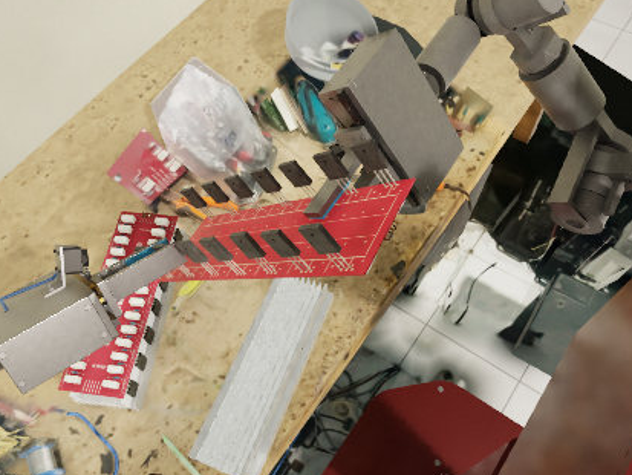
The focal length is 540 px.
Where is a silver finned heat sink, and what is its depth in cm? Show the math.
Pixel: (234, 423)
Edges: (234, 359), (296, 388)
Size in the image = √((296 − 234)² + (388 − 359)²) = 68 px
Actual size ≈ 10.1 cm
Depth = focal length × actual size / size in the image = 540 × 10.1 / 68 = 80.2 cm
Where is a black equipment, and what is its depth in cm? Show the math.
Pixel: (577, 248)
Edges: (563, 241), (584, 263)
Size in the image = √((584 − 563)² + (263 − 241)²) = 30 px
Actual size ≈ 8.4 cm
Depth = focal length × actual size / size in the image = 540 × 8.4 / 30 = 151.2 cm
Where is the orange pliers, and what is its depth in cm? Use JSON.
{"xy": [173, 198], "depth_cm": 97.8}
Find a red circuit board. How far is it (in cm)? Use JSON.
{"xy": [317, 247], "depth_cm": 38.9}
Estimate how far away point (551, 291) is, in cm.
154.3
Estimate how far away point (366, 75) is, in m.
0.47
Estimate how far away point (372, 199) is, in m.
0.44
